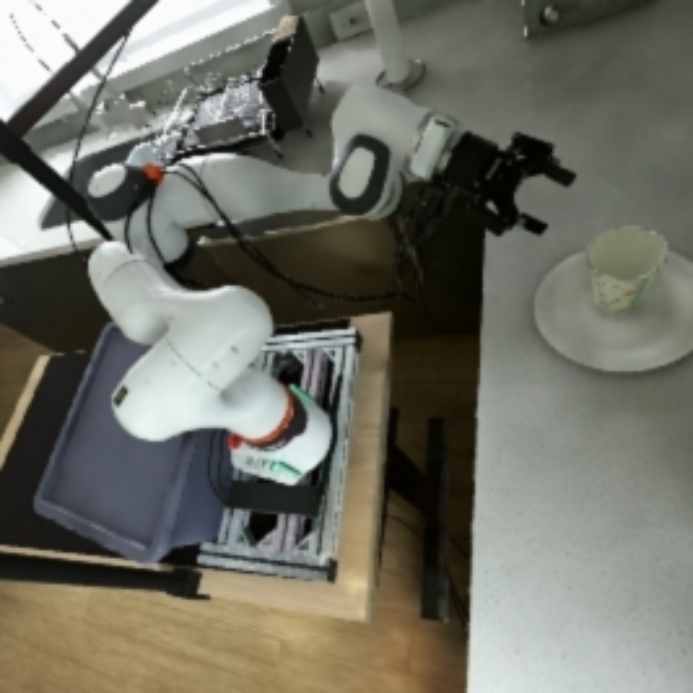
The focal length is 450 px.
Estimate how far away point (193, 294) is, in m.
0.626
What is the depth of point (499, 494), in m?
0.640
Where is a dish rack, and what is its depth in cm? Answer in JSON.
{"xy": [234, 128], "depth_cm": 118.7}
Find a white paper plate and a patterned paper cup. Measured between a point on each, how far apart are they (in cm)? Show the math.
White paper plate: at (608, 341), depth ≈ 67.2 cm
Patterned paper cup: at (613, 268), depth ≈ 68.2 cm
Difference in the image plane ≈ 11.1 cm
Depth difference = 68.2 - 67.2 = 1.0 cm
Distance = √(difference in the image plane² + depth difference²) = √(11.1² + 1.0²) = 11.1 cm
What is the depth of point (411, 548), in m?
1.515
